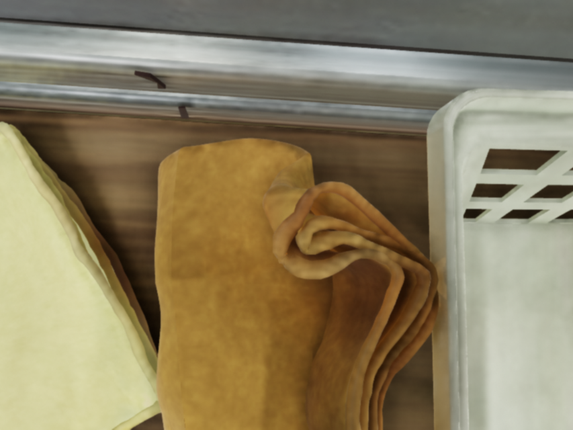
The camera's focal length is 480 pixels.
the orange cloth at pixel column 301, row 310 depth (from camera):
11cm
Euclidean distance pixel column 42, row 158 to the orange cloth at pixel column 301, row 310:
9cm
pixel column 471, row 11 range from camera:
9cm
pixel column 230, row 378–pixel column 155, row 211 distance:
6cm
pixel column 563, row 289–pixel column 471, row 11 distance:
10cm
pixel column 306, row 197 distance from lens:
8cm
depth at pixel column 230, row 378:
11cm
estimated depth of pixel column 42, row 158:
15cm
